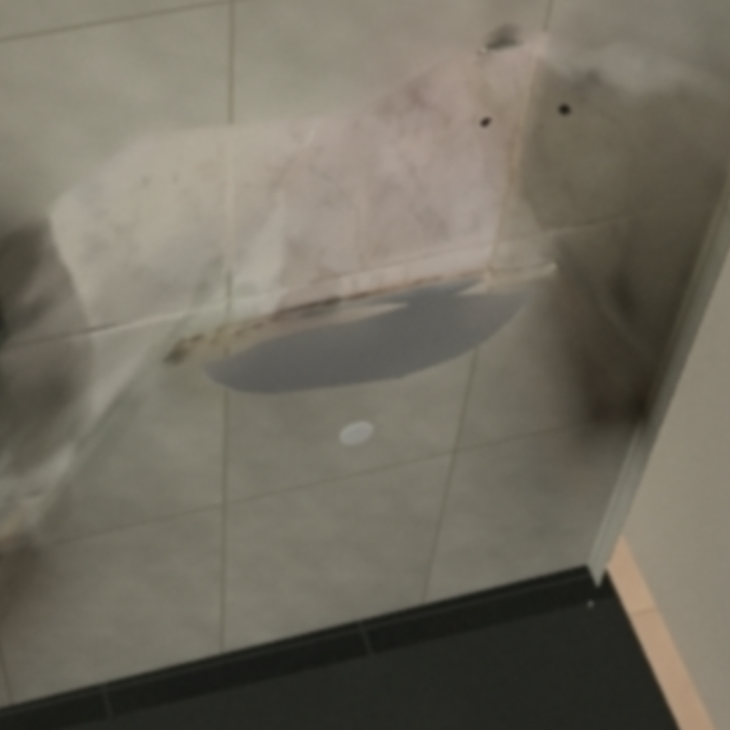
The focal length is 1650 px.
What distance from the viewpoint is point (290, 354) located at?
1870mm

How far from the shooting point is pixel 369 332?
1885 millimetres

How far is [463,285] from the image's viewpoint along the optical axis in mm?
1874

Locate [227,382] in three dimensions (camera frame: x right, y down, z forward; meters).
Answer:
(-0.156, 0.020, 1.874)

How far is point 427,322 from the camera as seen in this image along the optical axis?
190.5 centimetres

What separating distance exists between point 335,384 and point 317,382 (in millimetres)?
25

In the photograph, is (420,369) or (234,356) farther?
(420,369)

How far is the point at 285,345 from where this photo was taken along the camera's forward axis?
185.5cm

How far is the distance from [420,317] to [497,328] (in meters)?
0.12

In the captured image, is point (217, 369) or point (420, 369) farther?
point (420, 369)

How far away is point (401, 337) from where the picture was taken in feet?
6.27

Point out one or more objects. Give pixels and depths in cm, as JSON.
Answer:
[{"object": "grey half-oval slab", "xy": [373, 339], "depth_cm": 189.7}]

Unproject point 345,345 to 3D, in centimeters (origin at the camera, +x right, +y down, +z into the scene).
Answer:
(-2.2, -2.2, 189.0)

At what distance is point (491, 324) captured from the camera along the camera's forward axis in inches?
76.82

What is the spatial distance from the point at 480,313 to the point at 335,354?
177 millimetres

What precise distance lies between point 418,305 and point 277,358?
17.1cm

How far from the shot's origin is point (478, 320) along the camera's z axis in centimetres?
193.6
